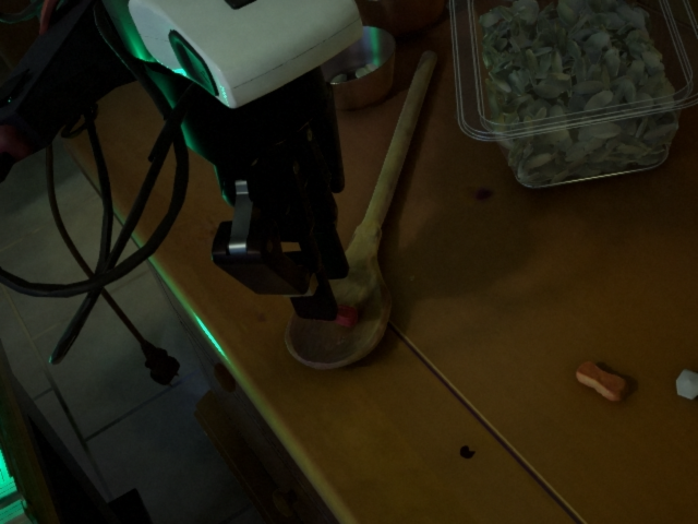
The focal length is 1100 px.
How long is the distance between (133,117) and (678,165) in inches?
16.44

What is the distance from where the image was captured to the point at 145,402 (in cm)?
187.0

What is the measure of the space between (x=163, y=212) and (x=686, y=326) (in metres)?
0.362

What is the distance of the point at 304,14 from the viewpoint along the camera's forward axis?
424 millimetres

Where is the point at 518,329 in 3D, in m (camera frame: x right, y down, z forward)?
(0.093, 0.037, 0.604)

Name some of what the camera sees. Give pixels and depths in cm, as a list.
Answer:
- power cord (158, 373): 104.0 cm
- wooden spoon (362, 296): 63.7 cm

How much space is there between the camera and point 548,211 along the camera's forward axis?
666 millimetres

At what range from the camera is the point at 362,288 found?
640mm

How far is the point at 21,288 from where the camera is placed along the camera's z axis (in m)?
0.427

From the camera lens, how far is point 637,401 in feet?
1.805

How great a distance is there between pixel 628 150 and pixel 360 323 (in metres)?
0.188

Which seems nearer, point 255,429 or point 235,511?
point 255,429

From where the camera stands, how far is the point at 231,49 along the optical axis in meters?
0.418

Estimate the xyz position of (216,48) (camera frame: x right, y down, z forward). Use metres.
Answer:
(-0.050, -0.081, 0.419)

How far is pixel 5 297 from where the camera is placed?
217.8 cm

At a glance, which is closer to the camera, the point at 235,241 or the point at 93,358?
the point at 235,241

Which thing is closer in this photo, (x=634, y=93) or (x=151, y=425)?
(x=634, y=93)

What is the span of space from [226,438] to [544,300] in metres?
1.116
